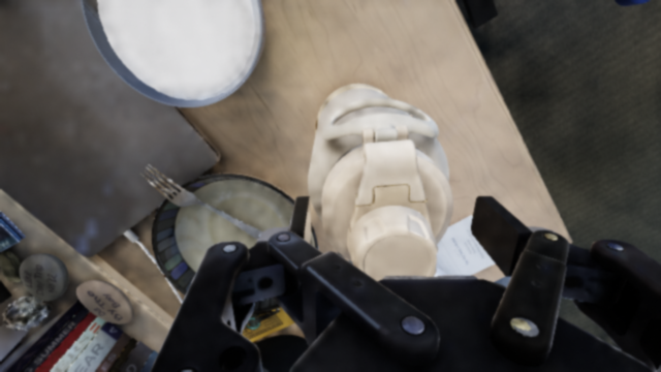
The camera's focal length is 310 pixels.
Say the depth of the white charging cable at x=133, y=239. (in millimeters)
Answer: Its depth is about 427 mm.
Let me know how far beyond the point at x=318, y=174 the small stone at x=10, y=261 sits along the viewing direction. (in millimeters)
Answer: Something like 241 mm.
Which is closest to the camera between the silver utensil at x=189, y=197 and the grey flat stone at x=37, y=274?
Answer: The silver utensil.
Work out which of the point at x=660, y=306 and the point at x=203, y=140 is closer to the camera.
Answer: The point at x=660, y=306 is in front.
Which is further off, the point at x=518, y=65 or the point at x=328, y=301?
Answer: The point at x=518, y=65 lies farther out.
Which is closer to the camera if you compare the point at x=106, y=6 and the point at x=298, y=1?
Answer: It looks like the point at x=106, y=6 is nearer.
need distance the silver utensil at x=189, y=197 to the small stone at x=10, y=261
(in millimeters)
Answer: ~302 mm
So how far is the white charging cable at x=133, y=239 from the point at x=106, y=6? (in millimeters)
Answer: roughly 288 mm
